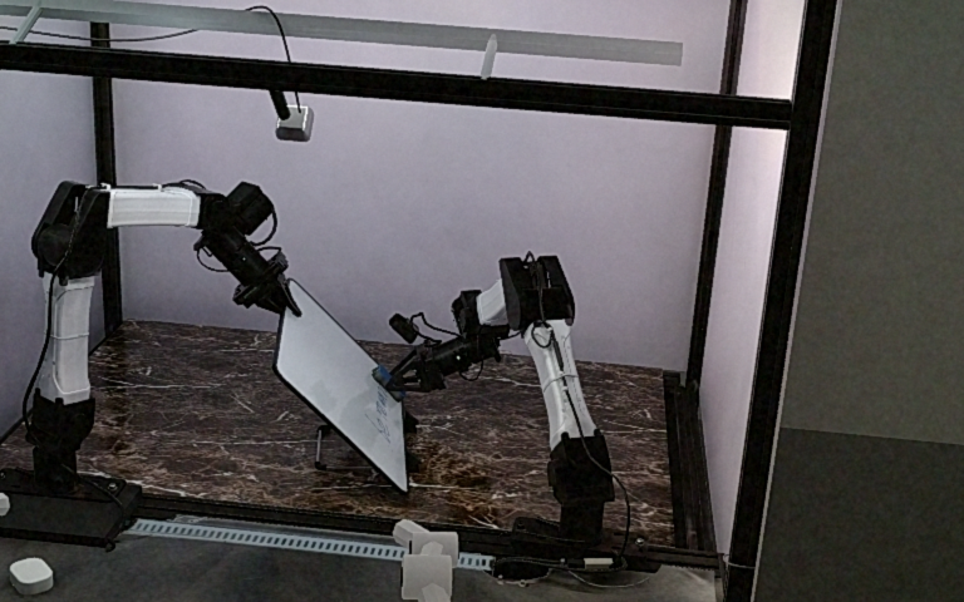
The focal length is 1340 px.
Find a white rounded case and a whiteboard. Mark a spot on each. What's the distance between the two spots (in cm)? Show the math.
White rounded case: at (39, 576), depth ≈ 179.8 cm
Whiteboard: at (329, 371), depth ≈ 217.1 cm
Difference across the image ≈ 43.1 cm
Depth difference = 217.1 - 179.8 = 37.3 cm
Straight-line distance = √(difference across the image² + depth difference²) = √(43.1² + 37.3²) = 57.0 cm
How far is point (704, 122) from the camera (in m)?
1.49
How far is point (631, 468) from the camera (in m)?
2.25
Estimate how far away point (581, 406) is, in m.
1.98
